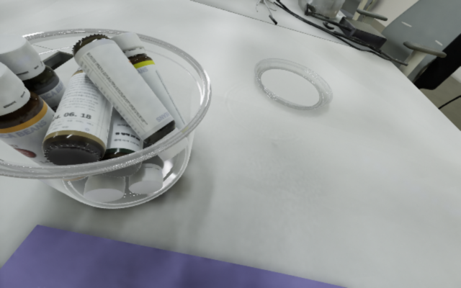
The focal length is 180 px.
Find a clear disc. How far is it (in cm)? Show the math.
Pixel: (293, 79)
Endpoints: (255, 66), (329, 103)
Size in the image = √((329 - 255)² + (103 - 66)²) = 83 px
Physical size ≈ 12.2 cm
Distance from the camera = focal length · physical size / size in the image = 180 · 12.2 / 83 = 26.5 cm
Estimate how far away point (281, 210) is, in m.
0.15
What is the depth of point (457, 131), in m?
0.30
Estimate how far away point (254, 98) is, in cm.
23.5
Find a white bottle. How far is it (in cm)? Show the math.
Pixel: (128, 86)
Endpoints: (108, 99), (139, 74)
Size in the image = √((139 - 108)² + (99 - 74)²) = 40 px
Physical size ≈ 2.3 cm
Distance from the camera = focal length · physical size / size in the image = 180 · 2.3 / 40 = 10.3 cm
